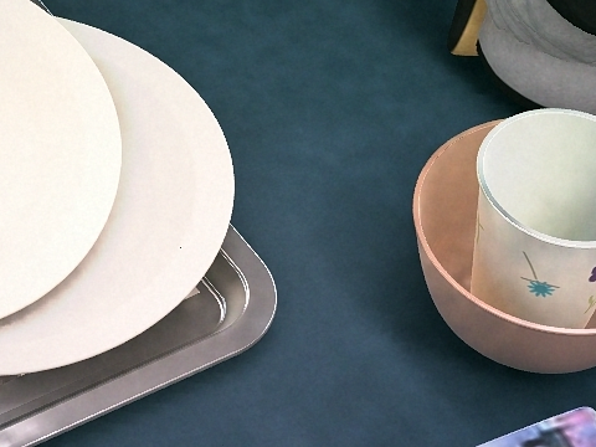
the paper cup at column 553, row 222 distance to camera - 1176 mm.
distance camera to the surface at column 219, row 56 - 1256 mm.
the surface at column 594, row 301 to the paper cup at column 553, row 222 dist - 52 mm.
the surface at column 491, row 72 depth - 1248 mm.
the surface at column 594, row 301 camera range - 1139 mm.
